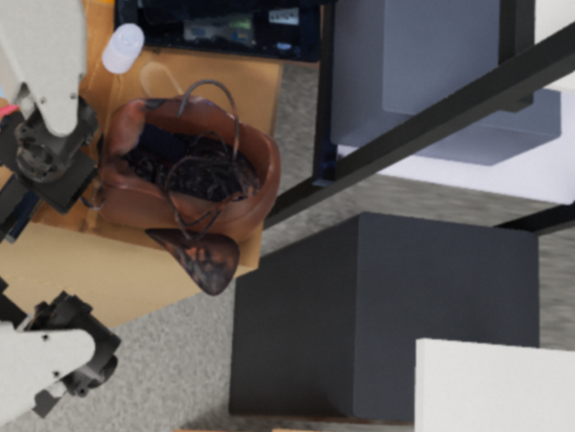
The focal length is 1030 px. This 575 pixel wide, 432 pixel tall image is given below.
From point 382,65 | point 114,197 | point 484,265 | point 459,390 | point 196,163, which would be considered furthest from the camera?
point 484,265

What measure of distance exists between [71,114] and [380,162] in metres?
0.654

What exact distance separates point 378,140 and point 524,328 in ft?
1.804

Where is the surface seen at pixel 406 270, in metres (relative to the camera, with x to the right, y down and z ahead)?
(0.206, 0.095, 1.805)

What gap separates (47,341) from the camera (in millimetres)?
794

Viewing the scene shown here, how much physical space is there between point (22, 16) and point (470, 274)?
1088 mm

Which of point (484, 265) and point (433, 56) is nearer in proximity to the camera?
point (433, 56)

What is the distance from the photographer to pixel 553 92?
159.4 cm

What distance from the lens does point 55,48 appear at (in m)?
0.980

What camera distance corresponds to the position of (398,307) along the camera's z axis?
1.787 m

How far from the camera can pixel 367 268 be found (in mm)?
1780

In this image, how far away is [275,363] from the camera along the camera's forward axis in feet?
6.936

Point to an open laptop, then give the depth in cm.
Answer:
[254,29], 141.3 cm

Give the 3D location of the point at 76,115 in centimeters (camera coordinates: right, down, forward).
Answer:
(-20.3, -9.6, 97.7)

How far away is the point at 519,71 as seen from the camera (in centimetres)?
116.7

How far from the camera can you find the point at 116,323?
7.289 feet

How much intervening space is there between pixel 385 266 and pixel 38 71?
0.945 meters

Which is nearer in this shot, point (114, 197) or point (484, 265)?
point (114, 197)
